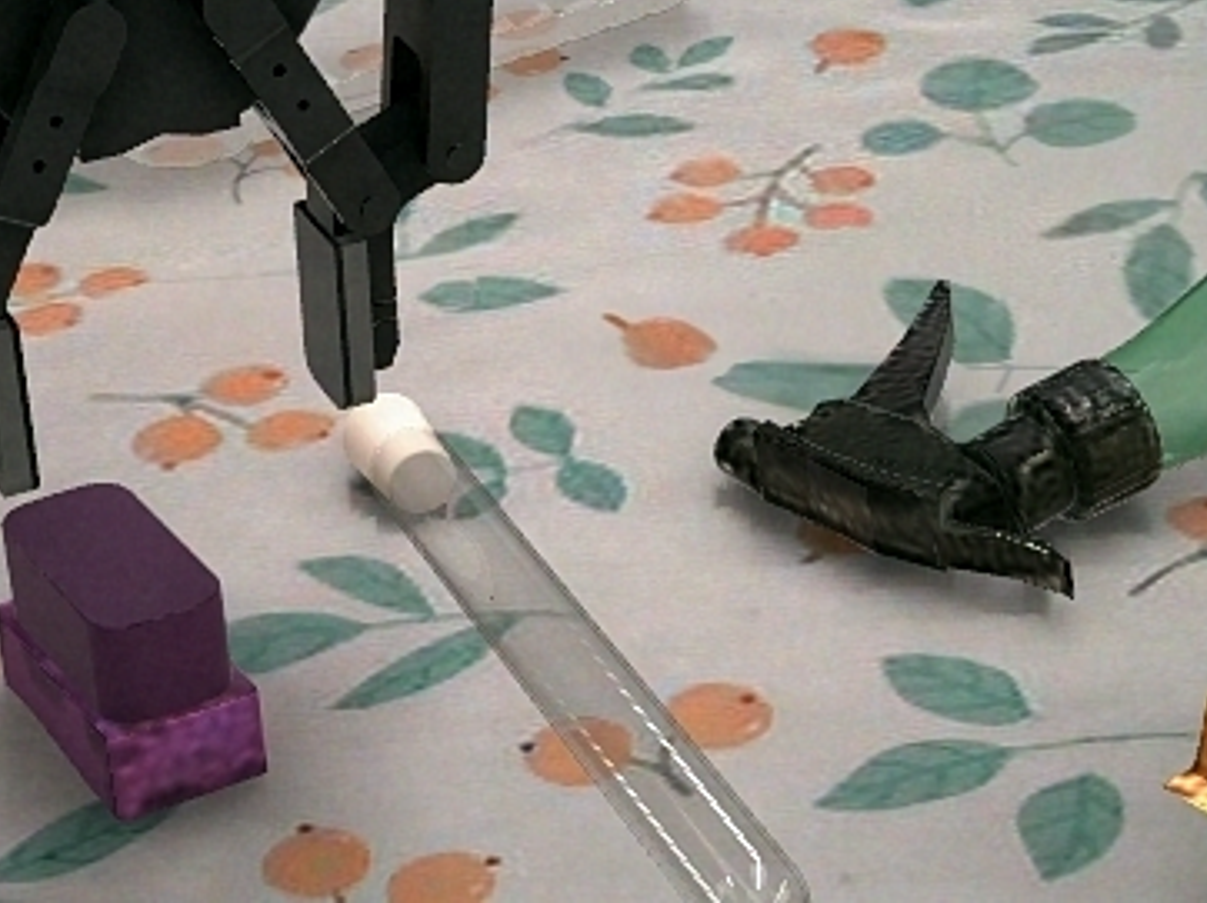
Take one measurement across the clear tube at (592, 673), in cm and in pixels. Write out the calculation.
True size ≈ 1.9 cm
Endpoints: (543, 714), (619, 652)
Apparent size = √((619 - 543)² + (714 - 652)²) = 98 px
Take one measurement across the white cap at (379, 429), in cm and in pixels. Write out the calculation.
True size ≈ 1.9 cm
Endpoints: (347, 456), (413, 401)
Apparent size = √((413 - 347)² + (456 - 401)²) = 86 px
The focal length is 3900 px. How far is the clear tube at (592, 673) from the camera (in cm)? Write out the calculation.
Depth = focal length × true size / apparent size = 3900 × 1.9 / 98 = 75.6 cm
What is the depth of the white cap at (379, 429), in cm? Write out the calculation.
Depth = focal length × true size / apparent size = 3900 × 1.9 / 86 = 86.2 cm
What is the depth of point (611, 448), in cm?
87.9
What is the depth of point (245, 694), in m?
0.761
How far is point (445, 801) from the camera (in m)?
0.757
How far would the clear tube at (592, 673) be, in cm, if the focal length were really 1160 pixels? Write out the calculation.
Depth = focal length × true size / apparent size = 1160 × 1.9 / 98 = 22.5 cm
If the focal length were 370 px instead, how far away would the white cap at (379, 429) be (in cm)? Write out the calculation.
Depth = focal length × true size / apparent size = 370 × 1.9 / 86 = 8.2 cm
